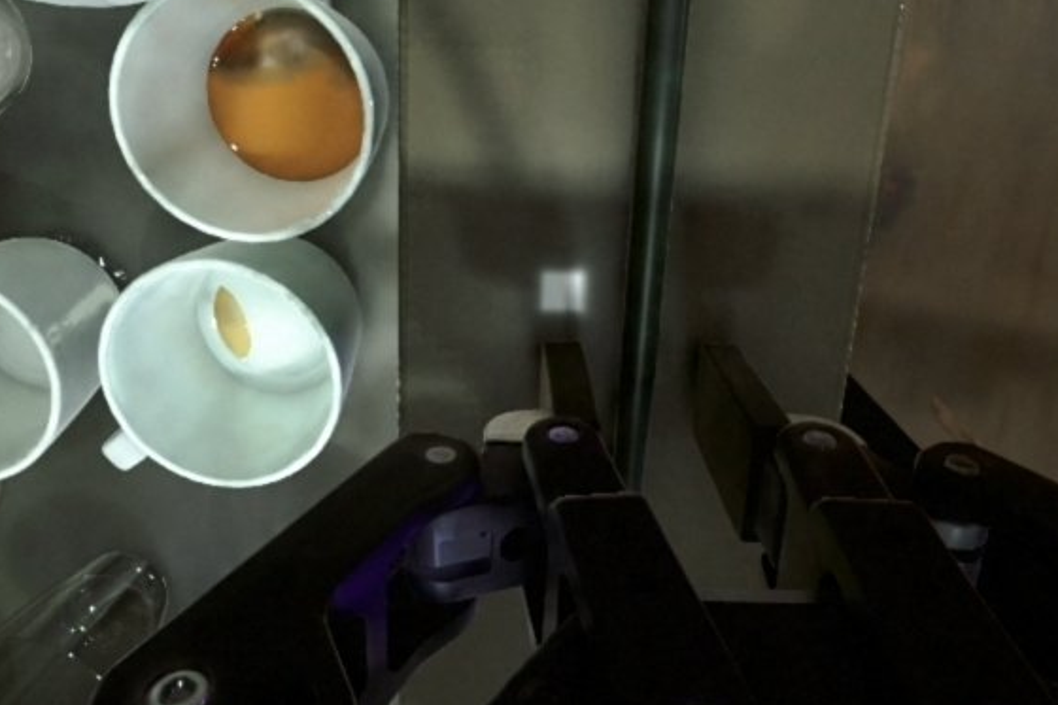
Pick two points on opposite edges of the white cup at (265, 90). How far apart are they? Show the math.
Real size ≈ 9.1 cm
Edges: (138, 180), (356, 28)
Size in the image = √((356 − 138)² + (180 − 28)²) = 266 px
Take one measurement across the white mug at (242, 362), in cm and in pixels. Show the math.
Real size ≈ 9.3 cm
Edges: (98, 370), (354, 357)
Size in the image = √((354 − 98)² + (370 − 357)²) = 256 px
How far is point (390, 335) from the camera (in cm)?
36.0
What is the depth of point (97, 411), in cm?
38.0
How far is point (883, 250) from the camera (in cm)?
111.8
